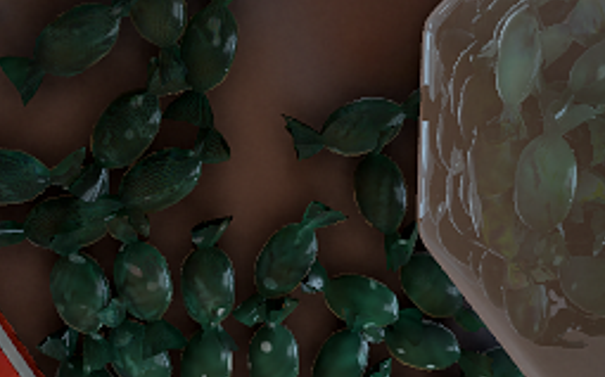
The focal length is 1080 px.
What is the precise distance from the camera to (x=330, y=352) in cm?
36.5

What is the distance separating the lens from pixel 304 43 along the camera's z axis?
34.4 centimetres

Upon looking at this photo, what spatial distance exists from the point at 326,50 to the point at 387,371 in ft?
0.369

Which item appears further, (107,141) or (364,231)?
(364,231)

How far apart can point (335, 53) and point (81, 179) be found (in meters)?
0.088

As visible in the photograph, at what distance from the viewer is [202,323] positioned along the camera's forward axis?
0.357 meters

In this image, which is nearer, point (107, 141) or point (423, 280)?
point (107, 141)

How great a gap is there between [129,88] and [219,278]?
0.218 ft

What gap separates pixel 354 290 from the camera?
1.176ft

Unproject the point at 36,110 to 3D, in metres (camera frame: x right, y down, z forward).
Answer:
(-0.081, -0.024, 0.338)

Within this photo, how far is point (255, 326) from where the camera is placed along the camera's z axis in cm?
36.9

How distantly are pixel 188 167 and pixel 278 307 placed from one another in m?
0.057

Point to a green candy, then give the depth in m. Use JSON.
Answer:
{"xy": [119, 141], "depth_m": 0.331}

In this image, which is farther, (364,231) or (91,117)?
(364,231)

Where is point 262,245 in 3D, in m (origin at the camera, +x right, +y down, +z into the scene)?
(-0.013, 0.019, 0.361)

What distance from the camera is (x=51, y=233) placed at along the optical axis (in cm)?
33.7

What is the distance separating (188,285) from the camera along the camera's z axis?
0.350 meters

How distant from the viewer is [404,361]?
0.371 meters
